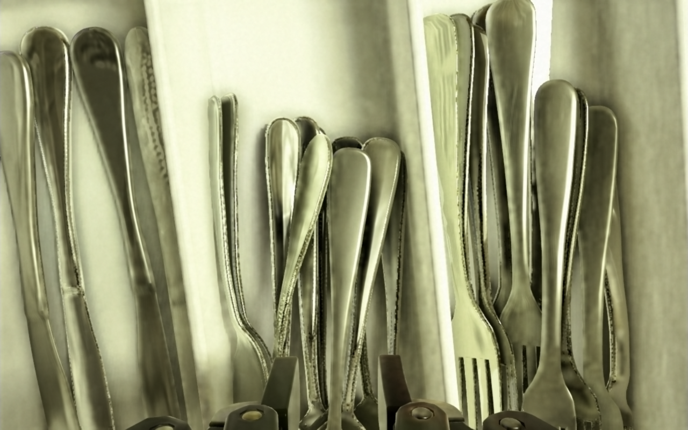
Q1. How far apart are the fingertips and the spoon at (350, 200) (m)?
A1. Close to 0.075 m.

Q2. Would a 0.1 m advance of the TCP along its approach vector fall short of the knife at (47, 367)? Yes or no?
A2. No

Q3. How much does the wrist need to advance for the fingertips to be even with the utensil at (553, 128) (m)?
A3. About 0.061 m, forward only.

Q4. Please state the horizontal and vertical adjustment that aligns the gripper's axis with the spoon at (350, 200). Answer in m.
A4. To center the spoon at (350, 200) on the tool axis, the gripper moves 0.004 m to the right and 0.054 m up.

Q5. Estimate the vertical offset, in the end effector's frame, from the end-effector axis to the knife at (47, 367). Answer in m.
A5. The up/down offset of the knife at (47, 367) from the tool axis, in the gripper frame, is 0.022 m down.

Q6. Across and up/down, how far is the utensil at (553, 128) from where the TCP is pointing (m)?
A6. Slide 0.088 m to the right and 0.083 m up.

